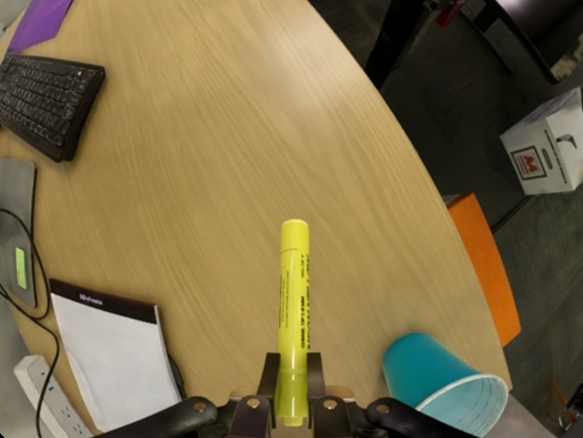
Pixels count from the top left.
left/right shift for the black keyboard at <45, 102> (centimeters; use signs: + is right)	-36.9
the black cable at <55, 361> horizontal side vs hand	left
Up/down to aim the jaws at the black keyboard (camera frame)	up
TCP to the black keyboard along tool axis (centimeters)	12.7
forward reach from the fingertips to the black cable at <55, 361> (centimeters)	8.5
